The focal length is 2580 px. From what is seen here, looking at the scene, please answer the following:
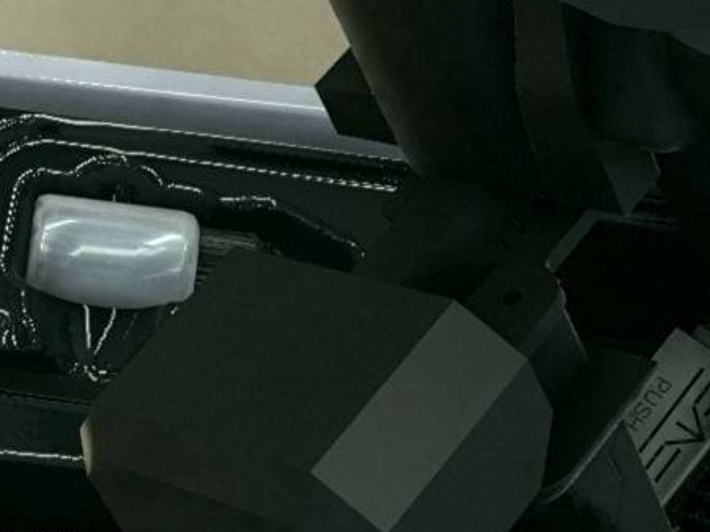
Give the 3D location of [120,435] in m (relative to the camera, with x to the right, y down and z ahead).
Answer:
(-0.033, 0.024, 0.362)

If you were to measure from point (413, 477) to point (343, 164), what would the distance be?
0.518 feet

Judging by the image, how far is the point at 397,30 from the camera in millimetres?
364

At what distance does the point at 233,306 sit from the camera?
370 millimetres

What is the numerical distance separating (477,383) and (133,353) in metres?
0.139

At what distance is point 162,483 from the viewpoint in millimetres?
357

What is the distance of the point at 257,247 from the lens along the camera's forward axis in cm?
48.4

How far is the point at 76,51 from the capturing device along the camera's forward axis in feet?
1.868

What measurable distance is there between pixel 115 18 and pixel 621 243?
14.0cm

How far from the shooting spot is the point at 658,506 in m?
0.417

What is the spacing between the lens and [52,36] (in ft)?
1.873

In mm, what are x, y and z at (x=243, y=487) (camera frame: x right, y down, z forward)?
(-15, 30, 345)

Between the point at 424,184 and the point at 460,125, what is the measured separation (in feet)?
0.086

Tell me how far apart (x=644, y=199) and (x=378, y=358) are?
6.07 inches

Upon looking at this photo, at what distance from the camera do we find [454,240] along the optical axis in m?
0.376

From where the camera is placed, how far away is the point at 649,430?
447 millimetres

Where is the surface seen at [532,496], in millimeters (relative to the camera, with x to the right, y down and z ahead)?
(25, 32, 358)
